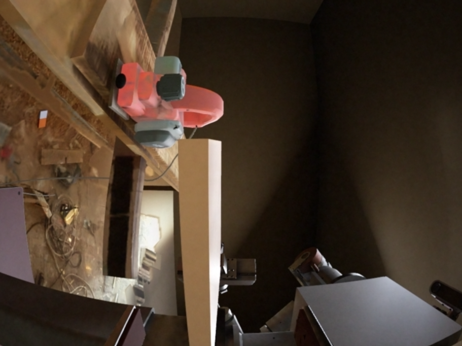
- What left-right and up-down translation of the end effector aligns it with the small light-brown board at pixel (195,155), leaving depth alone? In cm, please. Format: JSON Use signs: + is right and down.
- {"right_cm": -1.4, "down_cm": -8.6}
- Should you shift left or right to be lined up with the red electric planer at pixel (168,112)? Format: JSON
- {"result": "left"}
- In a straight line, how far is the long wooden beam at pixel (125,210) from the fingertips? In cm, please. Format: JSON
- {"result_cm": 42.1}
